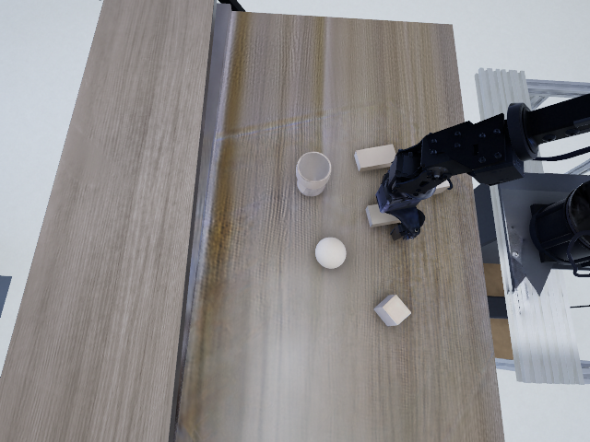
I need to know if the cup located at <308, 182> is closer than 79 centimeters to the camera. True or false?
true
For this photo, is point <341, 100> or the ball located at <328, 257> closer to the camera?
the ball located at <328, 257>
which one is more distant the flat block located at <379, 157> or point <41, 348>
the flat block located at <379, 157>
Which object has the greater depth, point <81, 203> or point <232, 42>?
point <232, 42>
